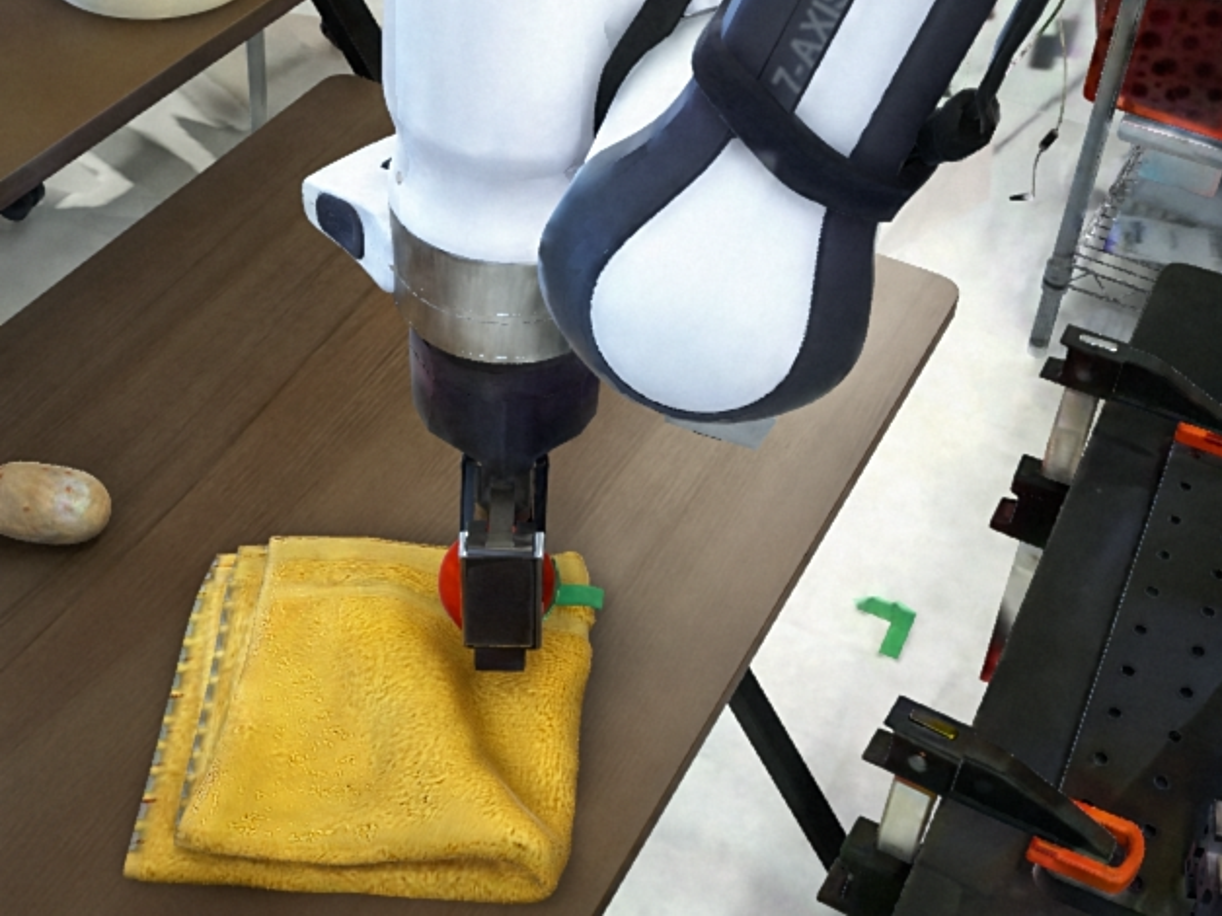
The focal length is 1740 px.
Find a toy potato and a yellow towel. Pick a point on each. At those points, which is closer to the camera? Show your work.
Toy potato: pixel (24, 505), depth ≈ 79.6 cm
Yellow towel: pixel (267, 784), depth ≈ 70.9 cm
Depths: 70.9 < 79.6
Closer: yellow towel
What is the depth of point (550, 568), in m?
0.77
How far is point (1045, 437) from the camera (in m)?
2.04
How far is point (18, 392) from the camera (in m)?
0.90
